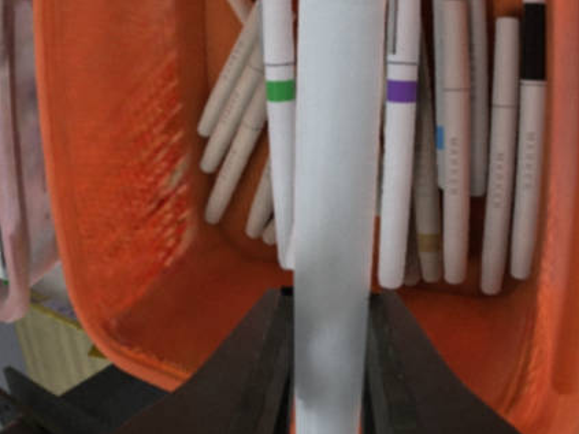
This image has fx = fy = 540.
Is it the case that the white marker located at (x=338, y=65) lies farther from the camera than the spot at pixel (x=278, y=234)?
No

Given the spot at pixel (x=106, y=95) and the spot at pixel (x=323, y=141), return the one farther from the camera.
The spot at pixel (x=106, y=95)

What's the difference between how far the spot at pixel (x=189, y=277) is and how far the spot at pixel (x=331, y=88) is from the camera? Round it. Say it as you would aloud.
Twenty-four centimetres

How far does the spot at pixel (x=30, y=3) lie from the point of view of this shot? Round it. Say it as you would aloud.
Thirty centimetres

